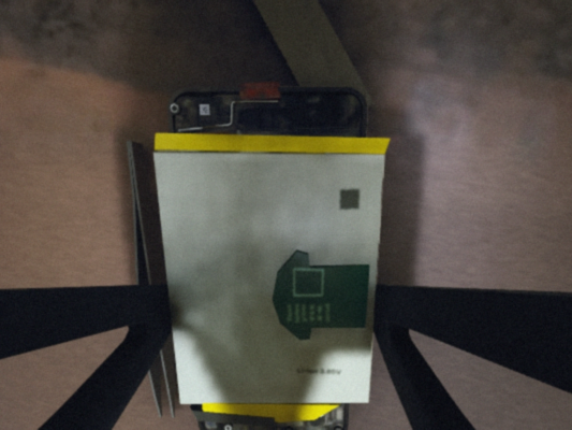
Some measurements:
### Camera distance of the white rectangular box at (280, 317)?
6.8cm

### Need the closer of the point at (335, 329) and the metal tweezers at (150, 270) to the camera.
the point at (335, 329)

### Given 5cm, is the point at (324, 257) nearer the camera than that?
no

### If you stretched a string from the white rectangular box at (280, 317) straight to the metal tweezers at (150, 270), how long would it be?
6.3cm

